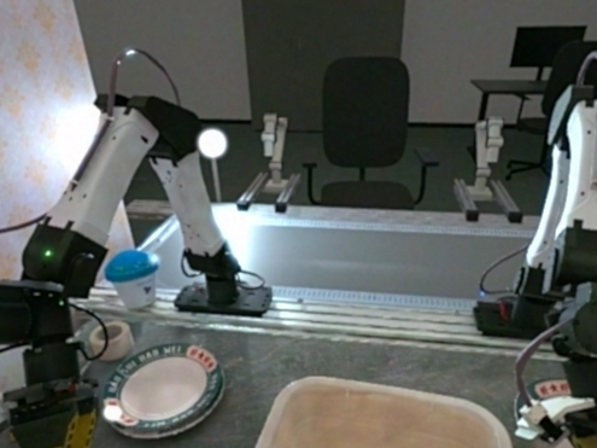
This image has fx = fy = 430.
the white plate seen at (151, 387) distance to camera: 674 mm
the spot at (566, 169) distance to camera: 635 mm
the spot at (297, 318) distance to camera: 855 mm
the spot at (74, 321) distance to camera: 933 mm
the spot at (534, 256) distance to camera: 696 mm
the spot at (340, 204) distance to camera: 2169 mm
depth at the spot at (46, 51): 868 mm
